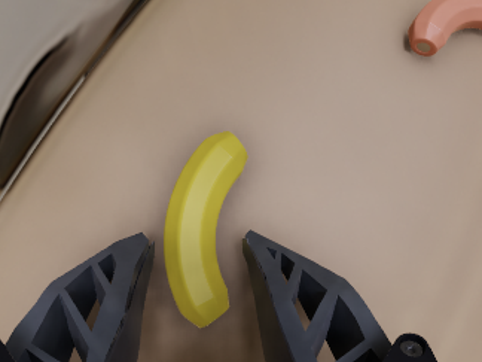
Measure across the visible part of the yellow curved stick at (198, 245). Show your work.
True span ~ 6.2 cm
Edges: (189, 320), (213, 135)
Span in the image = sqrt((213 - 189)**2 + (320 - 135)**2) = 187 px
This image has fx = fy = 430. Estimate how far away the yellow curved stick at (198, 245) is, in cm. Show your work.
Distance from the camera = focal length * true span / span in the image = 430 * 6.2 / 187 = 14.3 cm
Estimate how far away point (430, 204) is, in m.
0.15
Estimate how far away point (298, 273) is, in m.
0.11
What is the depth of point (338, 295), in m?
0.09
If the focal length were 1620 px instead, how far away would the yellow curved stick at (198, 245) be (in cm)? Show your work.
Distance from the camera = focal length * true span / span in the image = 1620 * 6.2 / 187 = 53.7 cm
